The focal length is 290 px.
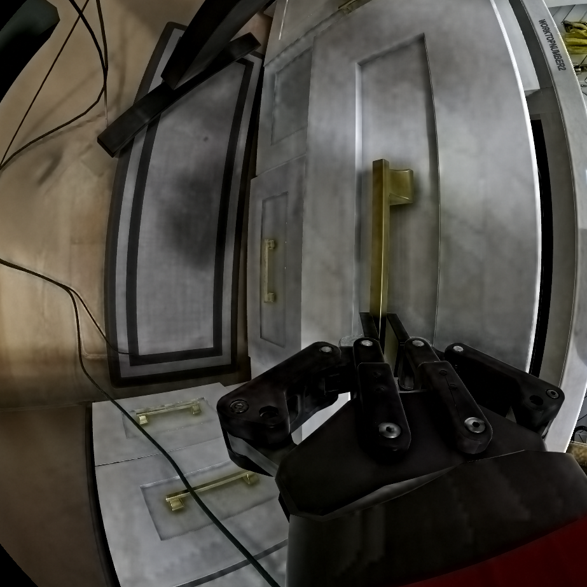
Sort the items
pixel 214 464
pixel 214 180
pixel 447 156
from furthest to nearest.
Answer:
pixel 214 180, pixel 214 464, pixel 447 156

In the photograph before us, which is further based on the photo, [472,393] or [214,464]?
[214,464]

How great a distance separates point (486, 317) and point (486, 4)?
0.201m

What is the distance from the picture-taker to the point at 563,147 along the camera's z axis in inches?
8.51

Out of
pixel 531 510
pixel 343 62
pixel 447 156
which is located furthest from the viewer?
pixel 343 62

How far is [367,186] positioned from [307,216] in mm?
62

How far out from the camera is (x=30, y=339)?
0.568 meters

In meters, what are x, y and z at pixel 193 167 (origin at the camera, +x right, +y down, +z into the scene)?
(-0.320, -0.383, 0.804)

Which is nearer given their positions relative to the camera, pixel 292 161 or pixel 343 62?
pixel 343 62

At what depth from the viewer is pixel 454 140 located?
0.127m

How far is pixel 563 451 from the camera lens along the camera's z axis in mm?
206

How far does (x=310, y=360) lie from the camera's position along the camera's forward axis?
0.110 meters

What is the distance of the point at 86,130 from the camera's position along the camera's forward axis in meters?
0.593

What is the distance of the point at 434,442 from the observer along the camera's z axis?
6.8 cm

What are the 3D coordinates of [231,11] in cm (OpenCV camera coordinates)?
(-14.3, -52.5, 35.4)

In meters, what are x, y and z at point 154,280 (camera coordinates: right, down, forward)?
(-0.406, -0.037, 0.782)

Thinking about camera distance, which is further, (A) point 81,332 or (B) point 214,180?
(B) point 214,180

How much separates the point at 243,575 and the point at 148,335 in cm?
69.9

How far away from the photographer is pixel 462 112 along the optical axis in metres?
0.119

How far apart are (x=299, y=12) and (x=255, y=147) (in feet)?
1.657

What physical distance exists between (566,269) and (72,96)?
1.173 m

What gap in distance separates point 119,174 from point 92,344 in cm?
47.8

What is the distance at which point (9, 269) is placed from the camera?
518 millimetres
